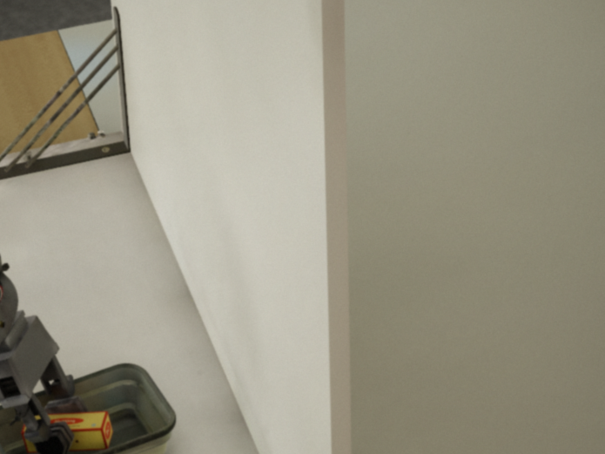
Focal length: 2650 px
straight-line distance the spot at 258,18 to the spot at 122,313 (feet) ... 2.1
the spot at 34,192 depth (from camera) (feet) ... 9.6
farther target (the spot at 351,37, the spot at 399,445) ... spot at 351,37
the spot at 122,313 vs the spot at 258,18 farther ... spot at 122,313
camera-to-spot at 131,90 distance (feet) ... 9.5
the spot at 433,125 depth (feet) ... 9.9
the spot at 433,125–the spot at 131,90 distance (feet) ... 1.2
